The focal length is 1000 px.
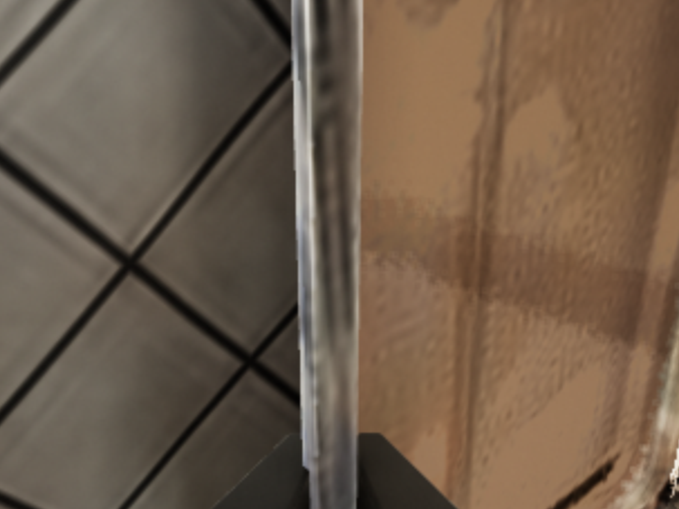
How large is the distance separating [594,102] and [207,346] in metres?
0.09

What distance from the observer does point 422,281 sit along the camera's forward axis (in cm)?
17.0

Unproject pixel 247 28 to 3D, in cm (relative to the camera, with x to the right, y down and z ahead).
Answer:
(-1.5, -3.8, 17.1)

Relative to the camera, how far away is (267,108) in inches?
7.09

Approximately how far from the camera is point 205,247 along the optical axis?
18.3cm

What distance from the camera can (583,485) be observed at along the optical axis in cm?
25.6

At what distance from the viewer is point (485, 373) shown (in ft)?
0.65

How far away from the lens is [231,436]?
0.21 metres

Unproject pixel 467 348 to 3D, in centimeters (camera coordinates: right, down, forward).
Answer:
(2.4, 1.8, 18.9)

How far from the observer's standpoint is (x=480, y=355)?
19.5 centimetres

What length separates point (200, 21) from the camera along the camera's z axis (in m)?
0.17

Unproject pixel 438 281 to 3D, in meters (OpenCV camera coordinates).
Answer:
(0.017, 0.005, 0.174)

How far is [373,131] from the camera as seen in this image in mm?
150
